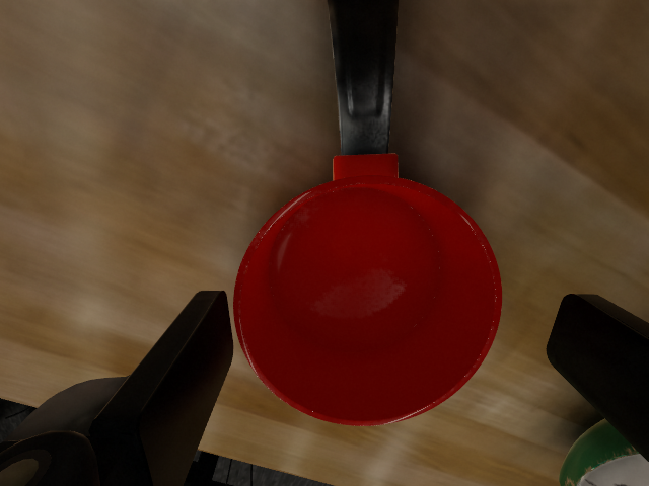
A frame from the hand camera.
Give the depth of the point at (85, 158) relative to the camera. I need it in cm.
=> 9.7 centimeters.
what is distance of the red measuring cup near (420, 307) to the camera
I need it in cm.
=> 11.0 centimeters or so.
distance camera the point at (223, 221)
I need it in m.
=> It's roughly 0.108 meters from the lens.
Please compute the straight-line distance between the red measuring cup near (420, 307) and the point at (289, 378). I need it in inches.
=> Straight line: 2.2 inches.
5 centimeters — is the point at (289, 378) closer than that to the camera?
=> No
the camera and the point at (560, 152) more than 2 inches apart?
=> Yes
